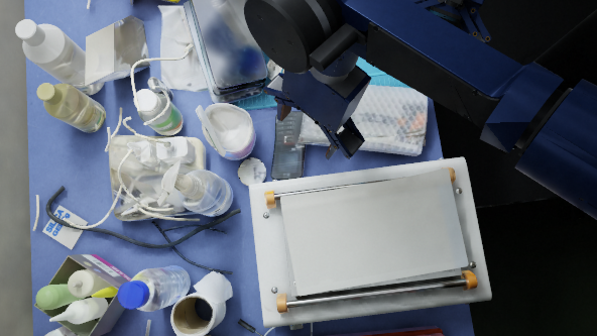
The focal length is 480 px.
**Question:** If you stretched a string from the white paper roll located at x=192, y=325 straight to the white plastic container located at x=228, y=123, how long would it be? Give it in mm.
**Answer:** 277

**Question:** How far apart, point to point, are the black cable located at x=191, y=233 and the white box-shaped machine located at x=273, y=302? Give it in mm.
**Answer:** 167

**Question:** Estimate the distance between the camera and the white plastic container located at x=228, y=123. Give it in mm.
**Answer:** 671

